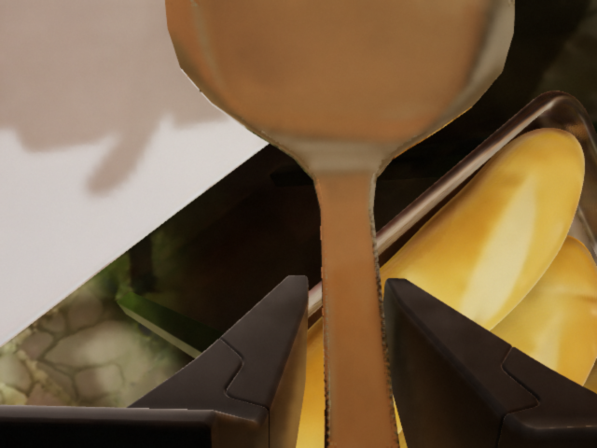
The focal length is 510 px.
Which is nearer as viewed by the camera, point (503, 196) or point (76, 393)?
point (503, 196)

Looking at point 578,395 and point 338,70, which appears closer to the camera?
point 578,395

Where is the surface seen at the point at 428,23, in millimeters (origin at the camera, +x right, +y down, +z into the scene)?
(36, -55, 141)

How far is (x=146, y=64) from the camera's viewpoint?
221mm

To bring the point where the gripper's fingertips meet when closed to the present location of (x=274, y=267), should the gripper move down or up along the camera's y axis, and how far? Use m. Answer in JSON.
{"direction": "down", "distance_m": 0.087}

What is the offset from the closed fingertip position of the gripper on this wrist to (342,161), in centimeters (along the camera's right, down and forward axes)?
(0.2, -3.1, 1.2)

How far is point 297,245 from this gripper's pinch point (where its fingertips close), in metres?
1.13

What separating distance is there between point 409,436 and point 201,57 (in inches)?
4.08

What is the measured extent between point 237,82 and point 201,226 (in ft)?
3.35

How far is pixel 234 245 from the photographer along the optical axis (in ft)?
3.84

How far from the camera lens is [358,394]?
0.09 metres

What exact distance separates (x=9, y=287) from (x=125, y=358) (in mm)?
951

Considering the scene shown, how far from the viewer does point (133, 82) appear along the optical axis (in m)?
0.22

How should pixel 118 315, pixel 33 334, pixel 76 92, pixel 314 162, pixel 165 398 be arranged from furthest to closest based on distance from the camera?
pixel 118 315 → pixel 33 334 → pixel 76 92 → pixel 314 162 → pixel 165 398

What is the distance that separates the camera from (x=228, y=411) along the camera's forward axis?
0.06 meters

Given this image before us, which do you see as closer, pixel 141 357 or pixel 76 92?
pixel 76 92

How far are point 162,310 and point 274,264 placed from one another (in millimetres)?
428

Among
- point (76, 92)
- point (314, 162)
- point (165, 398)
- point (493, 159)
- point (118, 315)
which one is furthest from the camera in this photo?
point (118, 315)

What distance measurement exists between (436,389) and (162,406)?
0.131ft

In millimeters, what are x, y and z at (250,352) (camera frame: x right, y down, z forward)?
(-6, 17, 69)

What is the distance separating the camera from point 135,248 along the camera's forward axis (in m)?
1.08

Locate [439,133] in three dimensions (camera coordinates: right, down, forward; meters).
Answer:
(0.239, -0.154, 0.868)

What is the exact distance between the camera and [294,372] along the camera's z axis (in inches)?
3.06

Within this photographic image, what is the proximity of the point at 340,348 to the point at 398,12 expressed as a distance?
0.10m

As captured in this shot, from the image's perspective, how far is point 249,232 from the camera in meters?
1.19

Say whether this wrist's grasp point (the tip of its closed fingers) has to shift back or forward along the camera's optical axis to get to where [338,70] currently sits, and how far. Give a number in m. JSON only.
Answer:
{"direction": "forward", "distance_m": 0.028}

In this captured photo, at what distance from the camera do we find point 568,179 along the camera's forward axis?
0.27 m
